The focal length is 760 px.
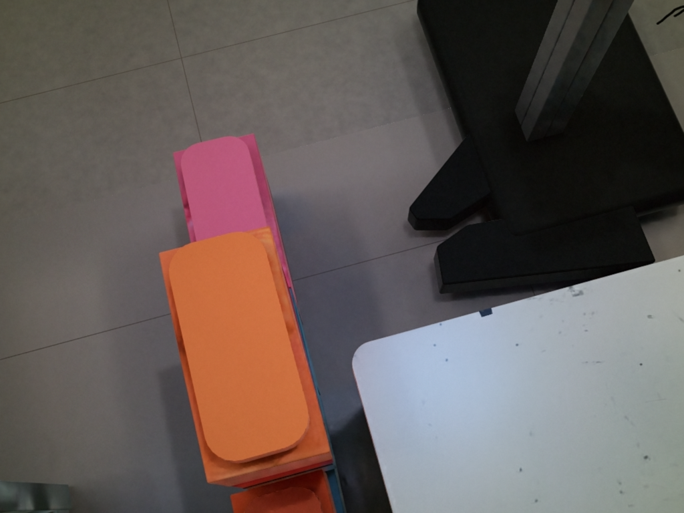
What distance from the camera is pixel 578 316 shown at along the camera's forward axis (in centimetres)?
102.3

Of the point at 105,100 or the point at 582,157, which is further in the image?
the point at 105,100

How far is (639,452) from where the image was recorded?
96.8 cm

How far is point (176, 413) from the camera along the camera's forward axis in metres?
1.533

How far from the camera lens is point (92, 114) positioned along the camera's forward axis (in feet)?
5.728

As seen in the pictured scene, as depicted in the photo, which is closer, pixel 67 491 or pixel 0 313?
pixel 67 491

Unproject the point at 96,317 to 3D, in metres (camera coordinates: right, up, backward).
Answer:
(-0.517, -0.129, -1.598)

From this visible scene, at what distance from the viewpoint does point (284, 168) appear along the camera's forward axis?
169.2cm

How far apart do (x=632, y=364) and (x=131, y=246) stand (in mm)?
1071

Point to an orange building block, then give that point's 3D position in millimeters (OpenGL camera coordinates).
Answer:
(249, 324), at (-114, -84, -935)

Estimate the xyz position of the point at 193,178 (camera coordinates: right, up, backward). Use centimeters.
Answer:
(-25.9, 13.7, -132.1)

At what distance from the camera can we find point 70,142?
1725 mm

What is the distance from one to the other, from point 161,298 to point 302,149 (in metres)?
0.452

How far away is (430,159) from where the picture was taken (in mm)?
1690

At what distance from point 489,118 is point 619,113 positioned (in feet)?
0.888

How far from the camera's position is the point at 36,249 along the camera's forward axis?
164.8cm

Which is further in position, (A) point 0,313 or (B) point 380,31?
(B) point 380,31

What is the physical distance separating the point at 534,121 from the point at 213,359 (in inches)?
34.33
